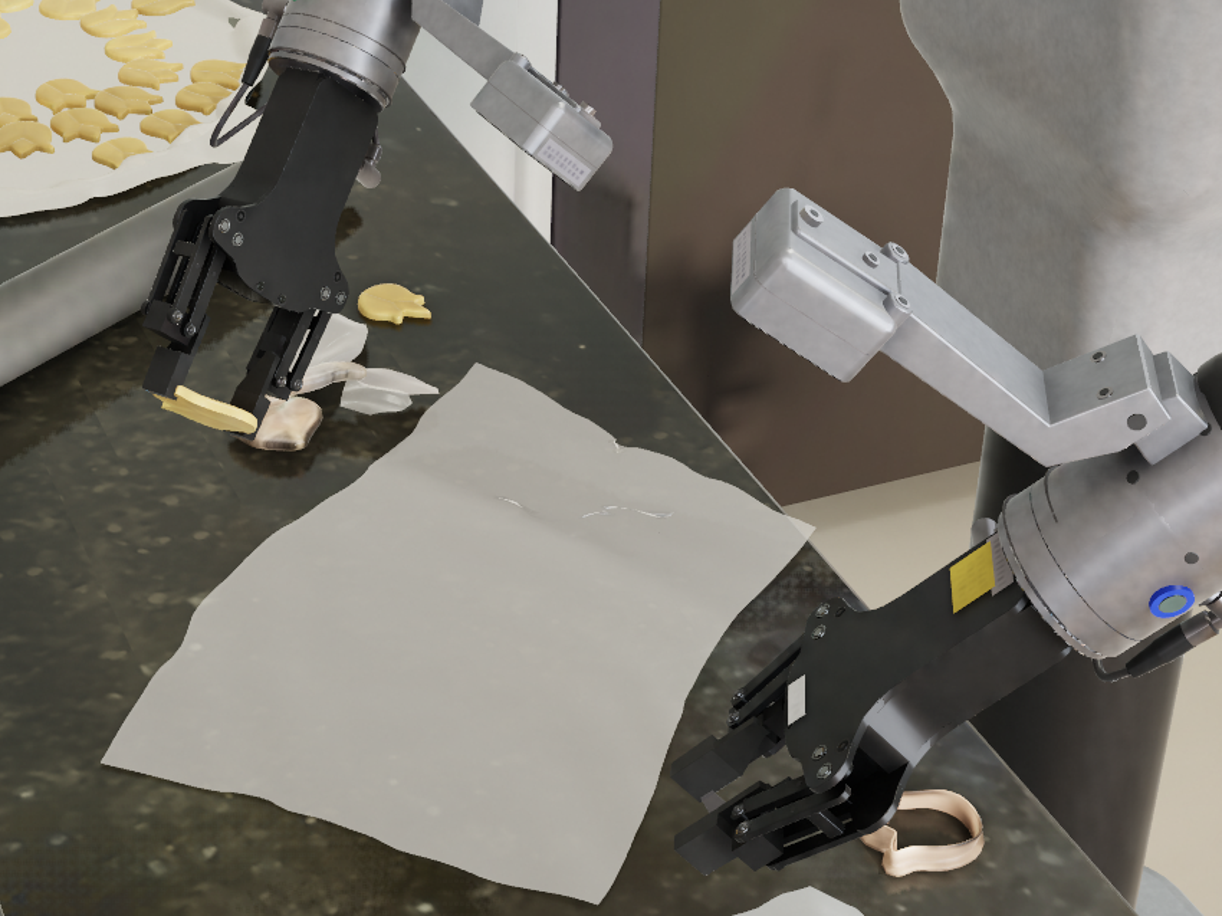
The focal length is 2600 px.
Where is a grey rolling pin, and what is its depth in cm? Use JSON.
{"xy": [36, 319], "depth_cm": 142.9}
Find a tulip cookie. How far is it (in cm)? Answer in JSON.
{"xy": [247, 423], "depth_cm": 108.5}
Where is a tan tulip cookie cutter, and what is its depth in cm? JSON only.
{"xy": [881, 839], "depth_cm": 113.1}
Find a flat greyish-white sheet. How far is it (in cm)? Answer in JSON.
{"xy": [503, 577], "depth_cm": 129.7}
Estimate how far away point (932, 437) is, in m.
2.768
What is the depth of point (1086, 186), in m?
1.259
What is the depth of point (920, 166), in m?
2.576
